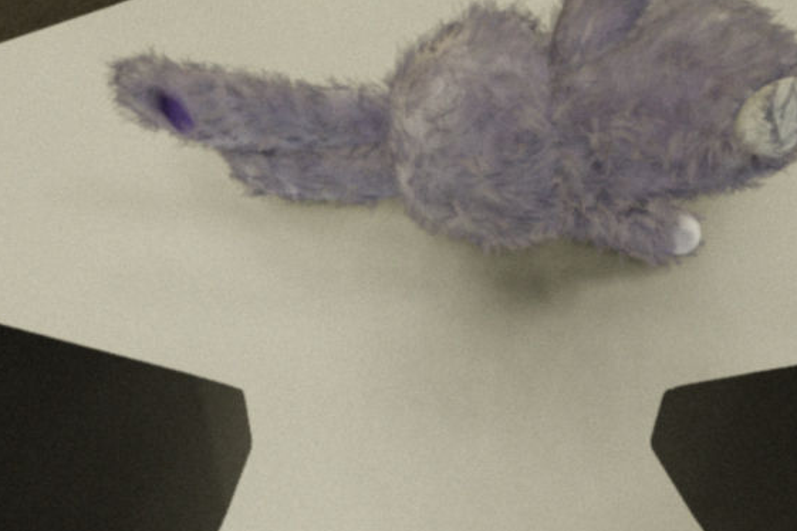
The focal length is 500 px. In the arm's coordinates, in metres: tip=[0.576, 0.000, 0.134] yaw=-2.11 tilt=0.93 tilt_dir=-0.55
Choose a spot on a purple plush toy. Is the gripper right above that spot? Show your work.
Purple plush toy: at (505, 135)
Going straight down, the gripper lands at: (413, 505)
Offset right in the picture ~ 0.041 m
Offset up in the picture ~ 0.154 m
Picture right, in the arm's axes = (cos(yaw), sin(yaw)) = (cos(-2.11), sin(-2.11)) = (-0.513, -0.858)
Picture up, in the arm's axes = (-sin(yaw), cos(yaw)) = (0.858, -0.513)
Move = offset right * picture right + offset up * picture up = 0.041 * (-0.513, -0.858) + 0.154 * (0.858, -0.513) = (0.111, -0.114) m
New position = tip + move = (0.576, 0.000) + (0.111, -0.114) = (0.687, -0.114) m
Length of the move = sqrt(0.111**2 + (-0.114)**2) = 0.159 m
Lined up (within 0.02 m)? 0.159 >= 0.02, so no
